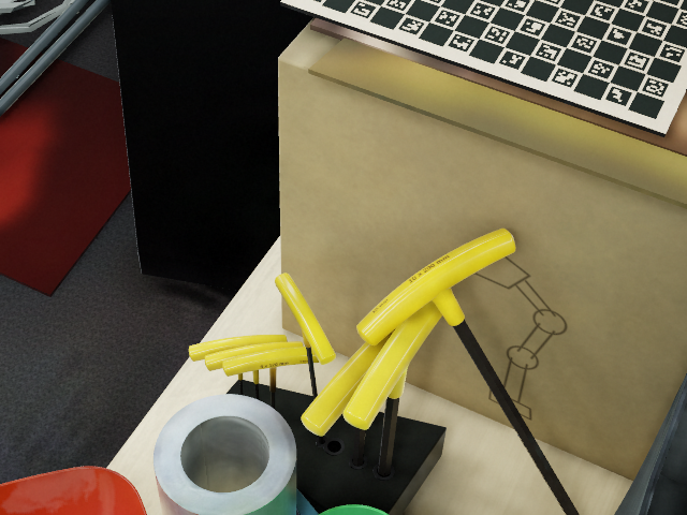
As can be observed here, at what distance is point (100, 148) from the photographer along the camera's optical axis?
97.30 inches

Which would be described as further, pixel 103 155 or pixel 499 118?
pixel 103 155

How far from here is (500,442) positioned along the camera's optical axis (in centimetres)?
98.1

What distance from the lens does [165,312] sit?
2.181 m

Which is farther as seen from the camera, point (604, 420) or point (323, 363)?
point (604, 420)

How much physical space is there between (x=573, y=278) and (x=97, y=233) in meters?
1.633

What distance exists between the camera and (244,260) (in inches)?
86.05

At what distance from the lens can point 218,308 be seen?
219.2cm

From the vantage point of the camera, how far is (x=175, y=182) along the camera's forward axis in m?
2.321

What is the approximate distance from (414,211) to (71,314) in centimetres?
144.8

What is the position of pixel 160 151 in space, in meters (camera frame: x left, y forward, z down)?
(0.393, 2.382, -0.227)

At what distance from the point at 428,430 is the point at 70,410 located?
1.240 metres

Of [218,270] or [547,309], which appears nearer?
[547,309]

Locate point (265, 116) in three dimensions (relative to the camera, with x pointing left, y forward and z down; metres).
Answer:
(0.173, 2.469, -0.315)

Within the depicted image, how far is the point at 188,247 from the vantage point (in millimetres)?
2203

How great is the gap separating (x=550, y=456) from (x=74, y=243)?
4.975ft

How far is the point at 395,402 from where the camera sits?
0.826 m

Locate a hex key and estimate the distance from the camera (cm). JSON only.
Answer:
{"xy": [411, 298], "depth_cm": 78.9}
